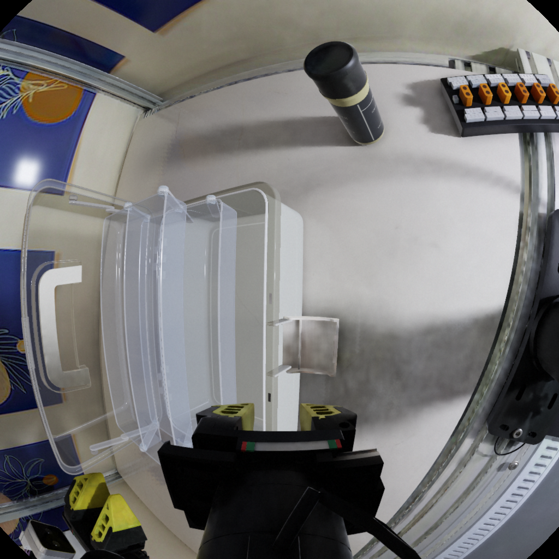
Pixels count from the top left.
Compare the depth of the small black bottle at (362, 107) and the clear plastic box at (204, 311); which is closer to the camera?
the small black bottle
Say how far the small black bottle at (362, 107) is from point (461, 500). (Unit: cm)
40.4cm
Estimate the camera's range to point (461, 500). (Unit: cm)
15.8cm
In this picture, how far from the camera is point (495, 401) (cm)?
15.5cm
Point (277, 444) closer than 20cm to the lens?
yes
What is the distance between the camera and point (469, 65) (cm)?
15.9cm
